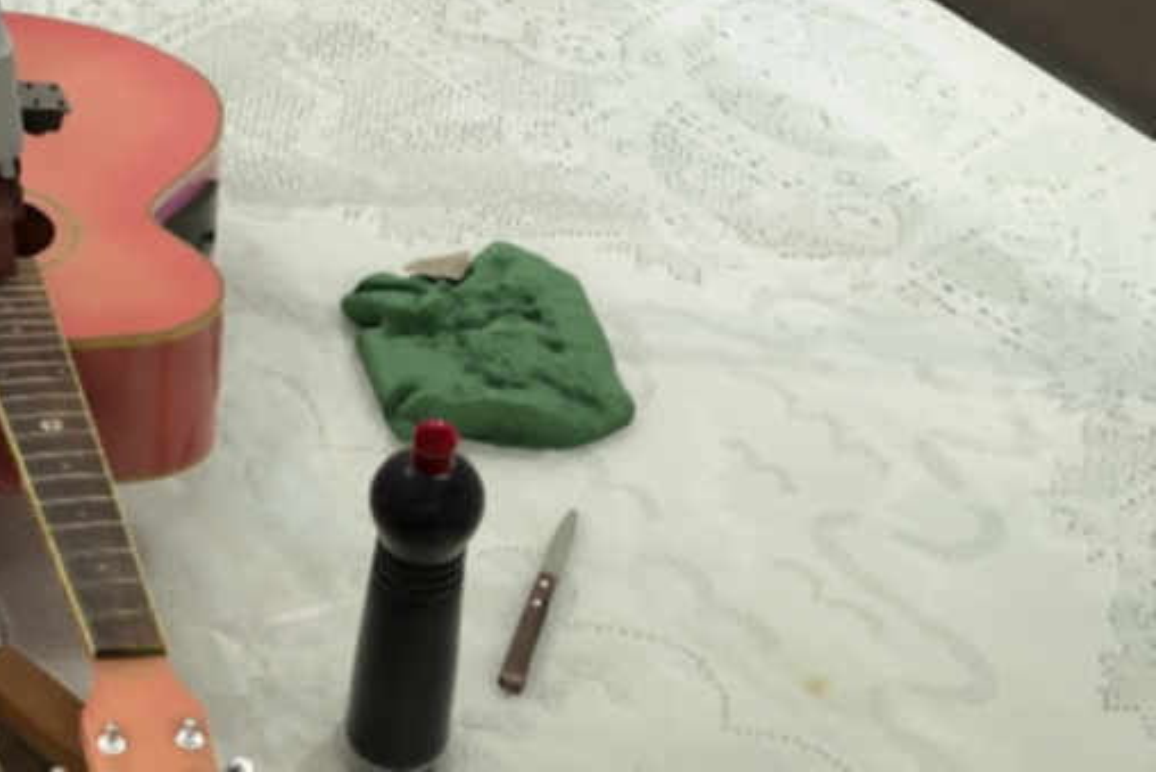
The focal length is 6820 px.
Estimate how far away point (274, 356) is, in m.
4.440
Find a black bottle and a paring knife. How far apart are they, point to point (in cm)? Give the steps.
Black bottle: at (397, 663), depth ~ 407.4 cm
Paring knife: at (538, 606), depth ~ 424.1 cm
Gap across the image ~ 9.9 cm
Depth gap = 424.1 - 407.4 = 16.7 cm
Distance = sqrt(gap across the image**2 + depth gap**2) = sqrt(9.9**2 + 16.7**2) = 19.4 cm
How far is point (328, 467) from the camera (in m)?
4.353
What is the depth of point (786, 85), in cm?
471.1
